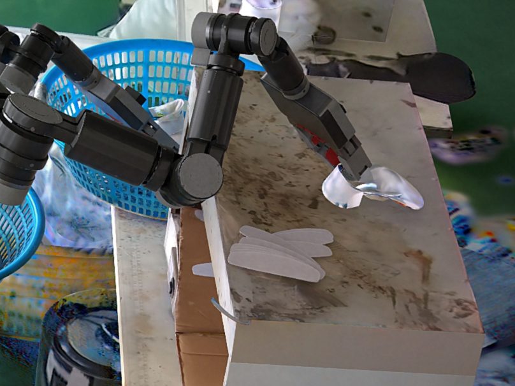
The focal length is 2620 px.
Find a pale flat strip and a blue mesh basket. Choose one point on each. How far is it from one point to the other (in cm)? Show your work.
Pale flat strip: at (250, 232), depth: about 422.3 cm
Blue mesh basket: at (134, 43), depth: about 520.1 cm
Offset across the image: about 41.9 cm
Depth offset = 520.1 - 422.3 = 97.8 cm
Total distance = sqrt(offset across the image^2 + depth offset^2) = sqrt(41.9^2 + 97.8^2) = 106.4 cm
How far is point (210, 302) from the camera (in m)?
4.565
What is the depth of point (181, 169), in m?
3.999
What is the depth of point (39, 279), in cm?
561.8
